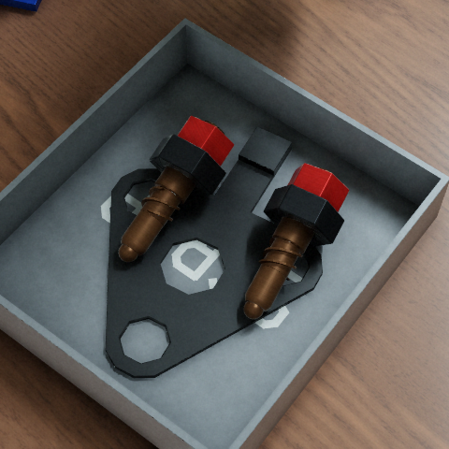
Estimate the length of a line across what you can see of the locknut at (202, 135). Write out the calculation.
Real span ≈ 3.0 cm
Edges: (185, 123), (229, 154)
Span in the image = √((229 − 185)² + (154 − 123)²) = 54 px
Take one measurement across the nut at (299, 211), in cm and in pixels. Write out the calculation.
Real span ≈ 4.2 cm
Edges: (271, 196), (338, 232)
Span in the image = √((338 − 271)² + (232 − 196)²) = 76 px
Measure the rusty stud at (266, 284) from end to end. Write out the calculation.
Real span ≈ 5.9 cm
Edges: (248, 318), (300, 222)
Span in the image = √((300 − 248)² + (318 − 222)²) = 109 px
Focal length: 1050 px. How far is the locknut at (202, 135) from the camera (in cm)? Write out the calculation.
Distance from the camera = focal length × real span / span in the image = 1050 × 3.0 / 54 = 58.3 cm
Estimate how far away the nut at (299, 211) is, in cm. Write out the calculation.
Distance from the camera = focal length × real span / span in the image = 1050 × 4.2 / 76 = 58.0 cm
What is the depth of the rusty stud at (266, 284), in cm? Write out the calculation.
Distance from the camera = focal length × real span / span in the image = 1050 × 5.9 / 109 = 56.8 cm
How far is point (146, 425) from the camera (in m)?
0.53
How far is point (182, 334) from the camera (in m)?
0.57
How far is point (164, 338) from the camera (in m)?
0.57
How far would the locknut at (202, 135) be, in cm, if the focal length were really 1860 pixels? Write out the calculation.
Distance from the camera = focal length × real span / span in the image = 1860 × 3.0 / 54 = 103.3 cm
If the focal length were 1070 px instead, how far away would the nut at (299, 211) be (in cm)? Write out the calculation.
Distance from the camera = focal length × real span / span in the image = 1070 × 4.2 / 76 = 59.1 cm
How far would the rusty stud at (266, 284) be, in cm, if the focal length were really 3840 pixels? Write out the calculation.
Distance from the camera = focal length × real span / span in the image = 3840 × 5.9 / 109 = 207.9 cm
